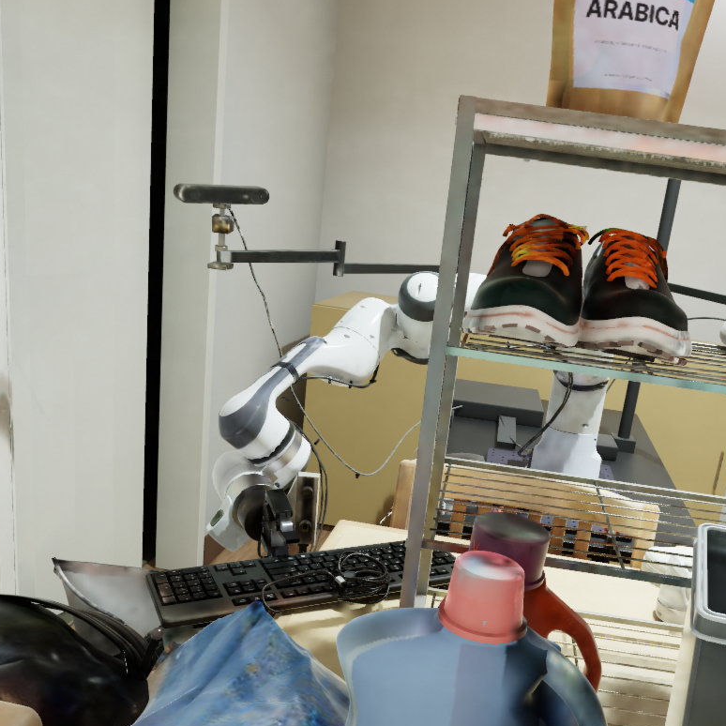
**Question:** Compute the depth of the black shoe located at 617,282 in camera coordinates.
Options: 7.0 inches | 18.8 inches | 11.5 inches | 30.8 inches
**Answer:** 30.8 inches

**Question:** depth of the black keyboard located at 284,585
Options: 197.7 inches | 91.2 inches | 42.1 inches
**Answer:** 42.1 inches

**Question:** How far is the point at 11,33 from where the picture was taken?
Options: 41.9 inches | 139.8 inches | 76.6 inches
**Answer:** 76.6 inches

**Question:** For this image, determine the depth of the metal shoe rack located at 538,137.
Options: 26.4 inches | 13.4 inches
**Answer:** 26.4 inches

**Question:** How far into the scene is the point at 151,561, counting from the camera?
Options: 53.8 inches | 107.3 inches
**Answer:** 107.3 inches

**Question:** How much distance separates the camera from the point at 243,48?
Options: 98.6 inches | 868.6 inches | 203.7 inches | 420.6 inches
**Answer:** 98.6 inches

